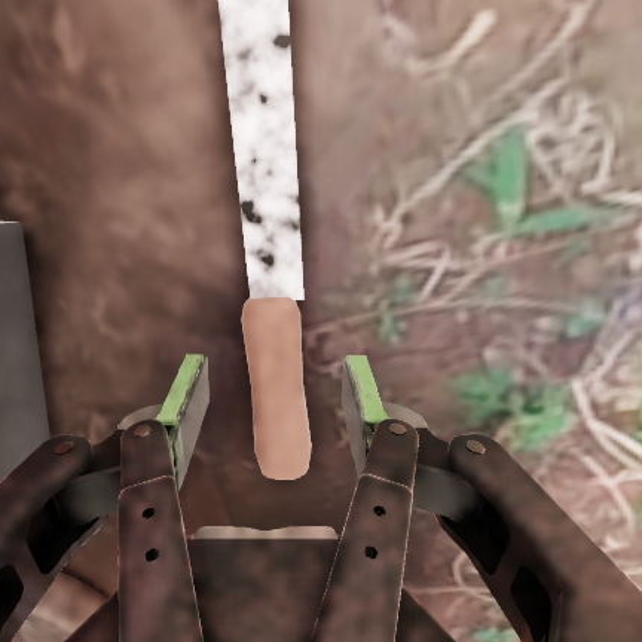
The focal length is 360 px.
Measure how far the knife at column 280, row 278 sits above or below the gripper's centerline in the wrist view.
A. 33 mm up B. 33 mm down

A.

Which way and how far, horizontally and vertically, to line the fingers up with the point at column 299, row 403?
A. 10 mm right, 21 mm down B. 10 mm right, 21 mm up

A.

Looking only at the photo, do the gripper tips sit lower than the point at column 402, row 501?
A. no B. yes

A.

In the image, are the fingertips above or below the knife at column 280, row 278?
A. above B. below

B.

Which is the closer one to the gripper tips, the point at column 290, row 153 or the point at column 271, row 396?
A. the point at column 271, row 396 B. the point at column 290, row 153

A.

